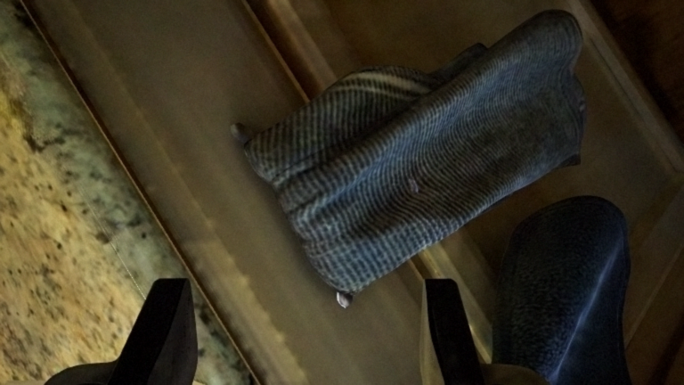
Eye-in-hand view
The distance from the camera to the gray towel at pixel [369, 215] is 40 cm.
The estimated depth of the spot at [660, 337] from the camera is 67 cm.
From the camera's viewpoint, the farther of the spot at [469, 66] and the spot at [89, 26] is the spot at [469, 66].
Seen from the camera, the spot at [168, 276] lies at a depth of 33 cm.
